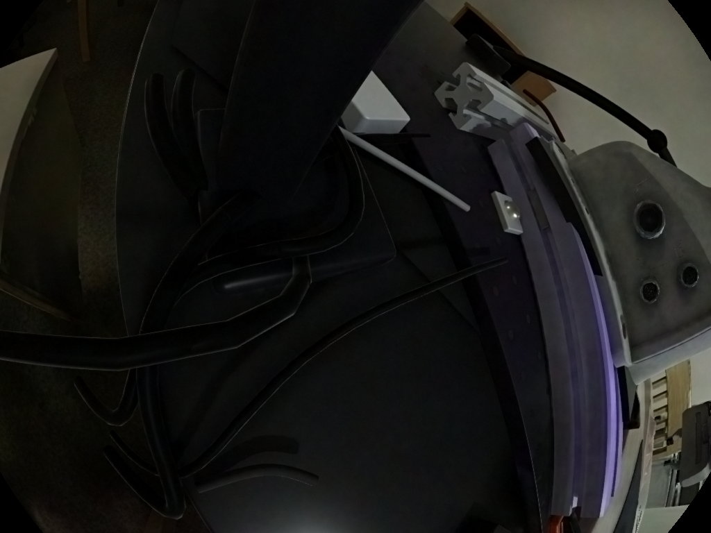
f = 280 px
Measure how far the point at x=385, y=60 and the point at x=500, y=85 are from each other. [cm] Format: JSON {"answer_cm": 10.1}
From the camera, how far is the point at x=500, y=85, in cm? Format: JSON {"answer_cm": 18.4}
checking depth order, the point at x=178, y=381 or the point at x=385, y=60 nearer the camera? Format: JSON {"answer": "point at x=178, y=381"}
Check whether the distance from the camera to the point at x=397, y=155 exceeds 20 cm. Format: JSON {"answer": false}
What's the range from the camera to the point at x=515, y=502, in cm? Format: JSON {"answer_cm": 11.2}
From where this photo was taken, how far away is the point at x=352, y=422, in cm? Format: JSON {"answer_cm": 9.2}
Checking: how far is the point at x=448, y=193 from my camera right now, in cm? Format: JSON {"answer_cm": 12.6}
